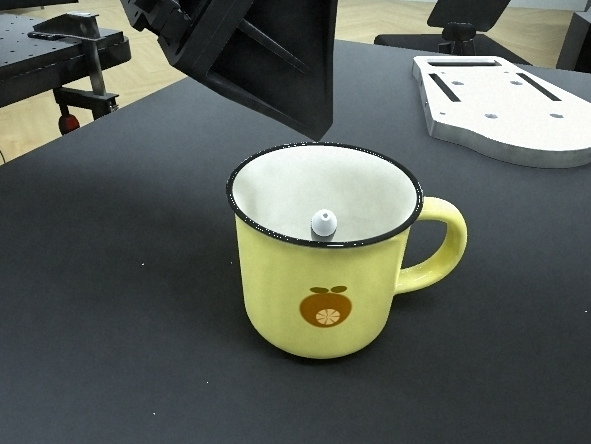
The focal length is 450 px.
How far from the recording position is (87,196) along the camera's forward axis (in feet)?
1.21

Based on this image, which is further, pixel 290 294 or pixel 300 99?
pixel 290 294

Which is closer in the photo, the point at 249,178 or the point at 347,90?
the point at 249,178

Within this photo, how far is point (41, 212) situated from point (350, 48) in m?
0.55

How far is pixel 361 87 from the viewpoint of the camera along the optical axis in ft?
1.92

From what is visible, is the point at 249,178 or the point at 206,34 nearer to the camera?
the point at 206,34

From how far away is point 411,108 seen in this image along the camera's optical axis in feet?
1.75

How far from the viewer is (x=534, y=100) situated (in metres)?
0.51

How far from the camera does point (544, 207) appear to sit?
0.37 meters

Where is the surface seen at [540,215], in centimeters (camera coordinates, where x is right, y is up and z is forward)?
(19.2, 0.5, 36.2)

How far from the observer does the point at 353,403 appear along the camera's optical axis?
22.8 centimetres

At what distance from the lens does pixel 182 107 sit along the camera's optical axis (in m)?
0.52

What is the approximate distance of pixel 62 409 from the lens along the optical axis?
8.63 inches

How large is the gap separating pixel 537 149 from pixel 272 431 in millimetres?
343

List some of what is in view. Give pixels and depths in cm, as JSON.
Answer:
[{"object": "yellow mug", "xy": [275, 220], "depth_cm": 27.8}, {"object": "pen", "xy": [326, 225], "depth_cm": 17.0}]

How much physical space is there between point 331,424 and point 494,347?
0.10 meters

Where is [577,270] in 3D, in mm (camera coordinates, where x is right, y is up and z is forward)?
(188, -32, 312)

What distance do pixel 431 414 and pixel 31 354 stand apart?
0.21 m
